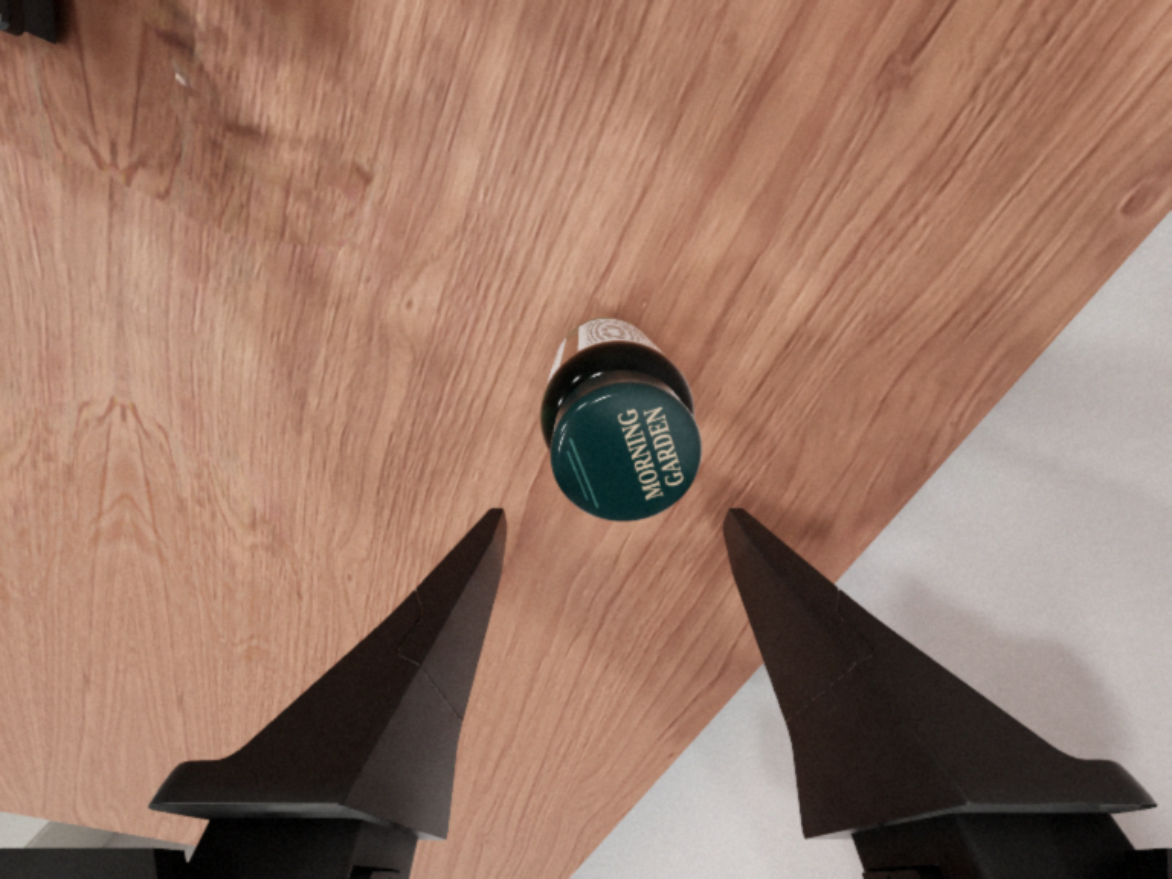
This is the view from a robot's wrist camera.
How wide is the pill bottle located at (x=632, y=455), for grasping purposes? Around 0.05 metres, I'd say.
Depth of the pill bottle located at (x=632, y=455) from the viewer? The depth is 0.10 metres.
